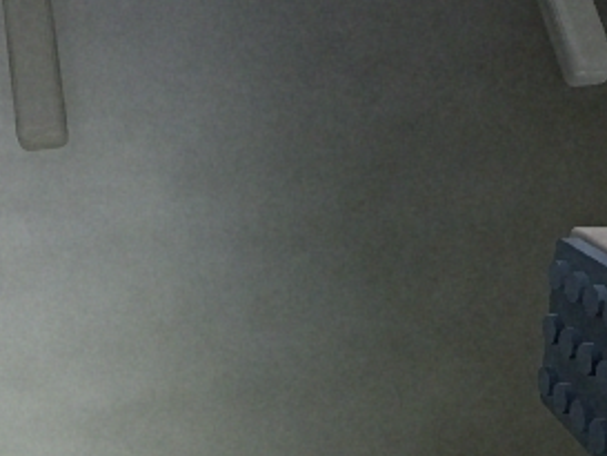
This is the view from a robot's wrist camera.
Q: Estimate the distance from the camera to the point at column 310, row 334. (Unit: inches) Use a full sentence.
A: The depth of the point at column 310, row 334 is 27.1 inches.
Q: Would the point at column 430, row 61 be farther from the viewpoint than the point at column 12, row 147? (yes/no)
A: Yes.
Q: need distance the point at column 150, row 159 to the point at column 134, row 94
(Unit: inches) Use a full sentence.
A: The point at column 150, row 159 and the point at column 134, row 94 sit about 2.6 inches from each other.
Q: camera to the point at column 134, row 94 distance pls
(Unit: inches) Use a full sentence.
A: Measured from the camera, the point at column 134, row 94 is 28.8 inches away.
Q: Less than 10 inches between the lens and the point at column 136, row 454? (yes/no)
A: No.
